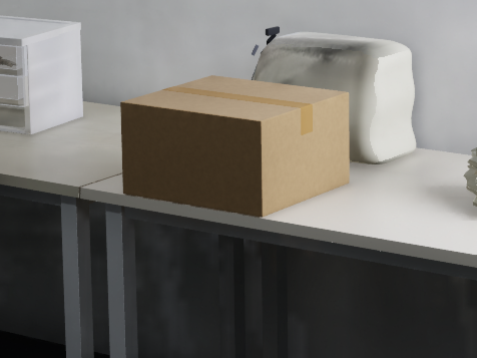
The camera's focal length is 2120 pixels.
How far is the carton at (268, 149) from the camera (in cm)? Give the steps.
Physical size ≈ 49.1 cm
Endpoints: (121, 131), (349, 160)
Size in pixels = √((349 − 121)² + (160 − 131)²) = 230 px
Depth = focal length × physical size / size in pixels = 2120 × 49.1 / 230 = 452.6 cm
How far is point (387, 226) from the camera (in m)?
4.205
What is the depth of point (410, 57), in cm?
475.8
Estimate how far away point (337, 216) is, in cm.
428.8
